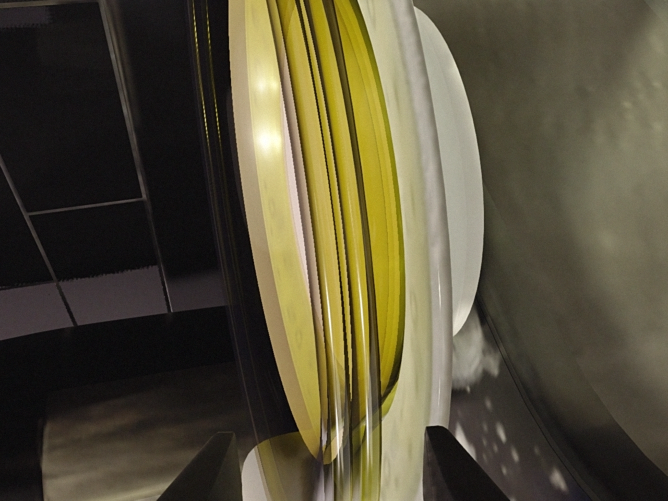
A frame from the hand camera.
(1) Which is farther out, the point at <193, 236> or the point at <424, 213>?
Solution: I'd go with the point at <193, 236>.
(2) Say the depth of the point at <104, 222>. Use cm.
Solution: The depth is 63.3 cm.
(3) In this image, which is closer: the point at <642, 360> or the point at <35, 47>?
Solution: the point at <642, 360>
(4) Work out how far the point at <32, 247> is from the camera's viewpoint. Use cm.
Solution: About 63.5 cm from the camera.
